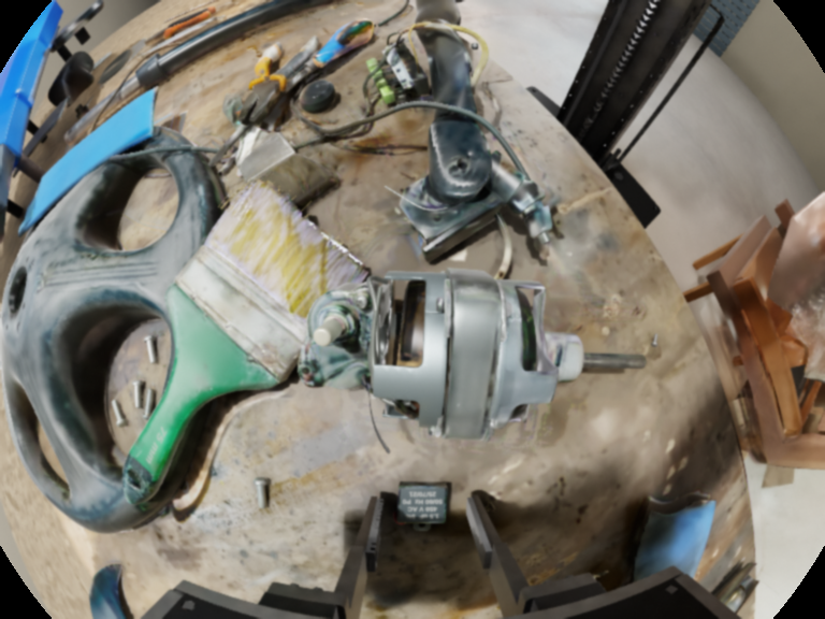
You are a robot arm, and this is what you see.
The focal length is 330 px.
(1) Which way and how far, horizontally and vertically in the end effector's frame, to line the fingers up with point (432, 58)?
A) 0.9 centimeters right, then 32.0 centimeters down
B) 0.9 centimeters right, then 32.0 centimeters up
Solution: B) 0.9 centimeters right, then 32.0 centimeters up
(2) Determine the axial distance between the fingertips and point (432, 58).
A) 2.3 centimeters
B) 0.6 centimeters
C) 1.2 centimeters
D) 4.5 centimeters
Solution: A) 2.3 centimeters
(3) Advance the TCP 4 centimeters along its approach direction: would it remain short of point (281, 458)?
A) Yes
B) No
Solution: B) No
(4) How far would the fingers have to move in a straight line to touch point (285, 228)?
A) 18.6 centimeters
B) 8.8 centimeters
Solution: A) 18.6 centimeters
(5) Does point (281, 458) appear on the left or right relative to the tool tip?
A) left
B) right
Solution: A) left
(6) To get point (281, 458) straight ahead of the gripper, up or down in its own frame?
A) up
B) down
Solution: A) up
